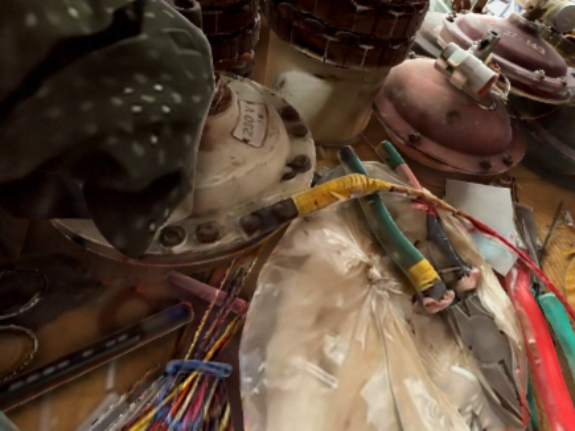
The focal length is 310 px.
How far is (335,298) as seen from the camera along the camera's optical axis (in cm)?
17.5

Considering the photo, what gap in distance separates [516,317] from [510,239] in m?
0.055

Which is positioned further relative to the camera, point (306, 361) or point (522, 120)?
point (522, 120)

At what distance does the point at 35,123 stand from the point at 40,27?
0.106 ft

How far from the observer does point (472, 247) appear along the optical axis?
0.683 ft

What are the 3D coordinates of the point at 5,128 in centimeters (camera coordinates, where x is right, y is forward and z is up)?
(-9.1, 13.3, 3.3)

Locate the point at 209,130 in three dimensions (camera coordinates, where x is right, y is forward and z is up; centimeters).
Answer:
(-3.8, 18.2, 4.9)

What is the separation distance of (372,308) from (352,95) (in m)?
0.163

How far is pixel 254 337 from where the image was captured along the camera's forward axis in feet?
0.531

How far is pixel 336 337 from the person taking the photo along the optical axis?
0.171 metres

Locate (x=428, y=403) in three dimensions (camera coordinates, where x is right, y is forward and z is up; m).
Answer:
(0.072, 0.158, -0.090)

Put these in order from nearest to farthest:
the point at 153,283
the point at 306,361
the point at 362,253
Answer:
the point at 306,361
the point at 362,253
the point at 153,283

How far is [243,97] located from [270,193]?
69 mm

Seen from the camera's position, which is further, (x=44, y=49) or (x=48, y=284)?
(x=48, y=284)

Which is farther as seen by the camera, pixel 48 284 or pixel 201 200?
pixel 48 284

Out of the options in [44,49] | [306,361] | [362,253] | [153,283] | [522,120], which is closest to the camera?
[44,49]

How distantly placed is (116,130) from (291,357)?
12.3 cm

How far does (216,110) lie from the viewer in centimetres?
17.3

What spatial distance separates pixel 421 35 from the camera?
1.212 feet

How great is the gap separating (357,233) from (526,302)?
124mm

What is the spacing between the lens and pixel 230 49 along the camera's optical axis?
251mm

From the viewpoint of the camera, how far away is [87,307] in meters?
0.204

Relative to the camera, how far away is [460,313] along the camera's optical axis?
18.6 cm
